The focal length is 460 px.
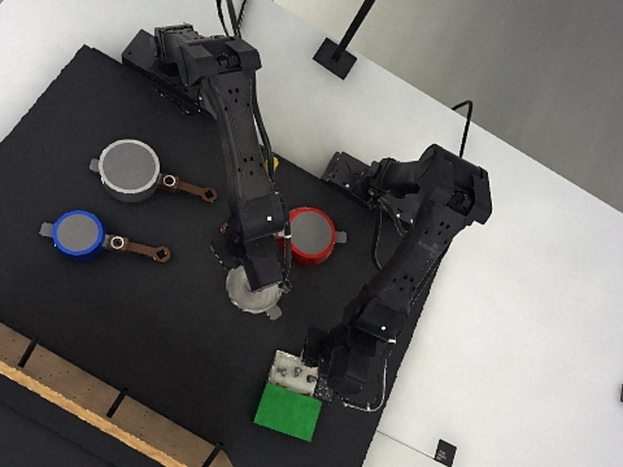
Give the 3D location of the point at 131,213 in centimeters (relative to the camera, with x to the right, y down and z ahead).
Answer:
(-38.1, -4.3, 94.9)

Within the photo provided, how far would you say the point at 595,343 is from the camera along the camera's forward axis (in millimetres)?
1262

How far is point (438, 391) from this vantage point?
1.090m

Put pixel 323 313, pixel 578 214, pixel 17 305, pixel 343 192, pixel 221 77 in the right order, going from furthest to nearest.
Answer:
pixel 578 214 > pixel 343 192 > pixel 323 313 > pixel 17 305 > pixel 221 77

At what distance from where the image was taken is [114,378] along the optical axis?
2.845ft

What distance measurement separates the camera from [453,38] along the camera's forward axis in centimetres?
233.0

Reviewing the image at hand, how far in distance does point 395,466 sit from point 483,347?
1.183ft

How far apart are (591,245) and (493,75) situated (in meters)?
1.313

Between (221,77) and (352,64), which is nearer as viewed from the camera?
(221,77)

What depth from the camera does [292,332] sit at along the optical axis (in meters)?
0.996

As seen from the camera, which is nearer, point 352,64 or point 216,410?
point 216,410

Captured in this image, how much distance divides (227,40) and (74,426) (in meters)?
0.726

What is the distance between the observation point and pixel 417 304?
1.105m

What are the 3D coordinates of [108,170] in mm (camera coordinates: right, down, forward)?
(-407, -126, 895)

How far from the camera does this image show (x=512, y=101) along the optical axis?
2347 mm

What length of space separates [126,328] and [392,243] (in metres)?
0.631

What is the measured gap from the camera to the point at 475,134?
1.307m

